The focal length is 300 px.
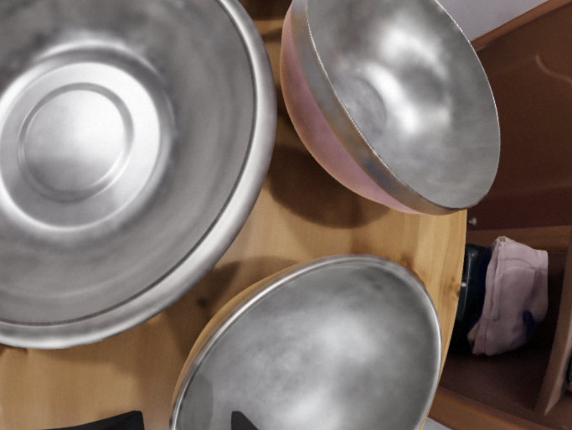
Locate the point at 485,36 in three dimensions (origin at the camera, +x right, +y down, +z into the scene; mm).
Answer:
(956, -799, 1016)

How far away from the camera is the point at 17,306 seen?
0.06 metres

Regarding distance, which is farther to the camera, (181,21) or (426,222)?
(426,222)

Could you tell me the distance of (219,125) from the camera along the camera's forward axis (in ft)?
0.34

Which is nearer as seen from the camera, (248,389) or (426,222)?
(248,389)

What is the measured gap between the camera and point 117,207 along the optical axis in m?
0.12

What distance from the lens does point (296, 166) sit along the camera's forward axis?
6.02 inches

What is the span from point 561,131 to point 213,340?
49.31 inches

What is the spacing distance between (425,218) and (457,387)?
44.7cm

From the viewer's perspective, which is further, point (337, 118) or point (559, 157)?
point (559, 157)

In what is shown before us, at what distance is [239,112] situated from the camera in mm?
98

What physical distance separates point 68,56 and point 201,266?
12.6 cm

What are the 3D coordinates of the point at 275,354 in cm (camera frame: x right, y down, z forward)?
(-0.3, 6.3, 12.7)

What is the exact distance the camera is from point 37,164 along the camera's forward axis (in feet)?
0.32

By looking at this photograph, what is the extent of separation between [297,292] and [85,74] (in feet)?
0.47

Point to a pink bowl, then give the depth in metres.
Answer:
(376,75), 0.162 metres

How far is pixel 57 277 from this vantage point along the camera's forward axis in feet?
0.27

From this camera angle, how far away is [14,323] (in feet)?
0.18

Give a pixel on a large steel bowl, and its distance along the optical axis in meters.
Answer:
(73, 82), 0.108 meters
